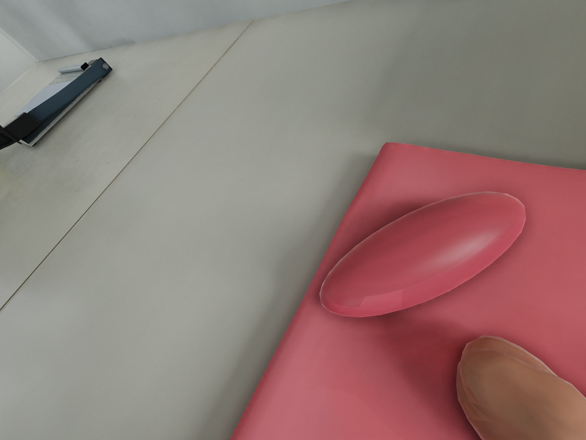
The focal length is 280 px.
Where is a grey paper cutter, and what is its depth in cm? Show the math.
Position in the image: (29, 139)
Edge pixels: (26, 143), (110, 71)
Size in the image = sqrt((110 - 26)**2 + (143 - 71)**2) = 111 px
Physical size ~ 24.1 cm
Depth = focal length * physical size / size in the image = 280 * 24.1 / 111 = 60.8 cm
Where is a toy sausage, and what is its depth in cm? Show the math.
Position in the image: (482, 234)
Edge pixels: (322, 305), (523, 204)
Size in the image = sqrt((523 - 322)**2 + (305 - 204)**2) = 225 px
Physical size ~ 9.2 cm
Depth = focal length * physical size / size in the image = 280 * 9.2 / 225 = 11.4 cm
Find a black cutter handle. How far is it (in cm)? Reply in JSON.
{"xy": [14, 130], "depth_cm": 54.7}
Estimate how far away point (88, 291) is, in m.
0.274
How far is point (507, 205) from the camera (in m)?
0.112
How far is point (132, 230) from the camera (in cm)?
29.7
